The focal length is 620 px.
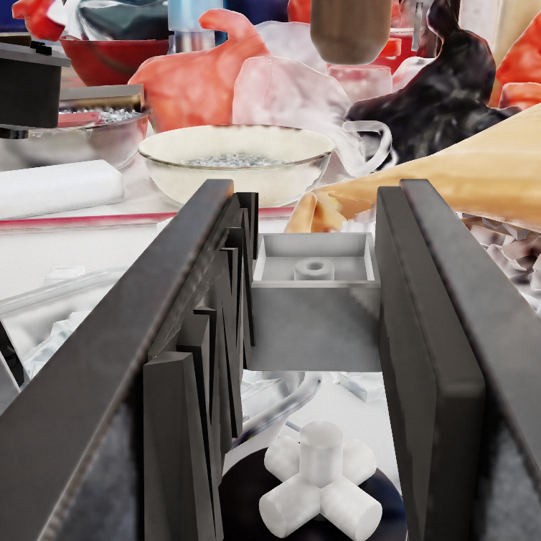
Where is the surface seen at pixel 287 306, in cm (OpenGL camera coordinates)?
(0.2, -0.4, -7.9)

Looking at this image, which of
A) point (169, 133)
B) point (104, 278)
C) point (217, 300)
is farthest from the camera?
point (169, 133)

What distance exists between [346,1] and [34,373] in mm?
206

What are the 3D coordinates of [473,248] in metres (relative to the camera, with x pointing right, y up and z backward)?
(0.019, 0.002, -0.059)

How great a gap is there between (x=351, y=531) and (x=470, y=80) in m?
0.59

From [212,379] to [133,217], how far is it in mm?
442

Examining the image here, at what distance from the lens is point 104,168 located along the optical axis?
1.801ft

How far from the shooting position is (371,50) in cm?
7.4

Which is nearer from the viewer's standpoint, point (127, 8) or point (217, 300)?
point (217, 300)

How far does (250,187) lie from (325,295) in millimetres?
415

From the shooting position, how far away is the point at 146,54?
1.03 m

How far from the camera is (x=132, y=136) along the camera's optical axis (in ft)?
2.02

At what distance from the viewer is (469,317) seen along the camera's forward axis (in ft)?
0.15

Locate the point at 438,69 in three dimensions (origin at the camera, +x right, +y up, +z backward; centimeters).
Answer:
(17.1, 20.5, -62.1)

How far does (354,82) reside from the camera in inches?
28.74

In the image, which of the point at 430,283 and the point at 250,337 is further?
the point at 250,337

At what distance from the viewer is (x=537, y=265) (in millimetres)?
311

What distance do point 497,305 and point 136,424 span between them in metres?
0.03

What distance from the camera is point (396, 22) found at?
83.1 centimetres

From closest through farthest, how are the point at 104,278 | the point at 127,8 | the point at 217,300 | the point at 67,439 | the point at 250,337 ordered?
the point at 67,439 → the point at 217,300 → the point at 250,337 → the point at 104,278 → the point at 127,8

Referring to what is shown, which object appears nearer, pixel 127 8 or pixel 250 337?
pixel 250 337

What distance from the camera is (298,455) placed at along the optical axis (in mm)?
104

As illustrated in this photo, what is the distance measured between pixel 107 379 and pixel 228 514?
69 mm
